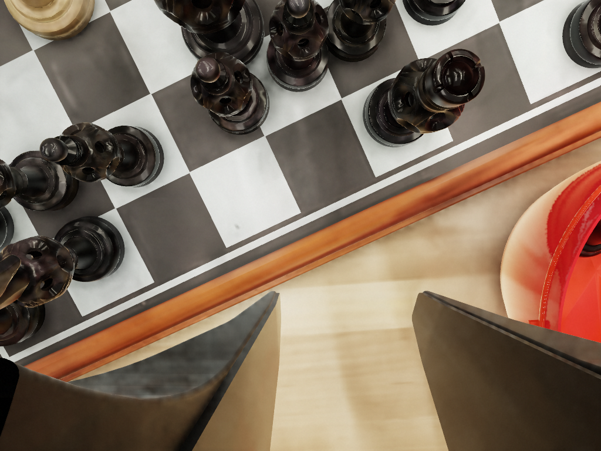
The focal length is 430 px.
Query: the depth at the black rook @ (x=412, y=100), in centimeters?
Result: about 15.4 cm
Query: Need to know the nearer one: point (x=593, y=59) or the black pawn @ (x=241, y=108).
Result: the black pawn @ (x=241, y=108)
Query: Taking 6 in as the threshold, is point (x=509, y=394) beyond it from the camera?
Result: no
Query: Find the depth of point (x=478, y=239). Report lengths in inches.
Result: about 9.0 in
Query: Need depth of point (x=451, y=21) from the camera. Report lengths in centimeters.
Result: about 19.4 cm
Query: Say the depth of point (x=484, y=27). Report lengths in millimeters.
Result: about 194 mm
